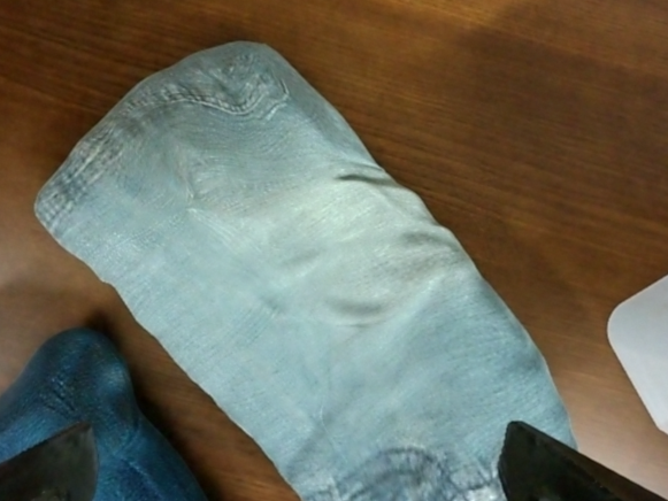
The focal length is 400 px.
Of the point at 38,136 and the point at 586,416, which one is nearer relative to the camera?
the point at 38,136

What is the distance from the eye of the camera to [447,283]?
0.590 feet

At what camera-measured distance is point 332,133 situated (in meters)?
0.17

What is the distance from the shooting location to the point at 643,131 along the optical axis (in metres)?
0.24

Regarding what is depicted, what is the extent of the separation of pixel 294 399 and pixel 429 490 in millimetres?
68

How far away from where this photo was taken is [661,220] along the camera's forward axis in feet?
0.78

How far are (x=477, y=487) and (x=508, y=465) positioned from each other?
88mm

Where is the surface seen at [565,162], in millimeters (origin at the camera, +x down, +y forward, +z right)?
(-50, 232, 130)

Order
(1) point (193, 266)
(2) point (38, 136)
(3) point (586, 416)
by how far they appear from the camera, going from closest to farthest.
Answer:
(1) point (193, 266) < (2) point (38, 136) < (3) point (586, 416)

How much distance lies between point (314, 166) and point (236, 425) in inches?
5.88

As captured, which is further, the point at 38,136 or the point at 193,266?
the point at 38,136

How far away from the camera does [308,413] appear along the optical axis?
0.19m

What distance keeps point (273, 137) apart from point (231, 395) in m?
0.12

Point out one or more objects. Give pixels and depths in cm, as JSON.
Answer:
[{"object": "folded light blue jeans", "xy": [212, 180], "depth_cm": 16.4}]

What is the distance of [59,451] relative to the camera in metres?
0.07

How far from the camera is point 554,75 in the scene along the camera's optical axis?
0.23 metres

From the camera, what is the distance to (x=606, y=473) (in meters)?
0.07

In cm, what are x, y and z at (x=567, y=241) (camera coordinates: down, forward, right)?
(-0.5, 23.2, 13.1)
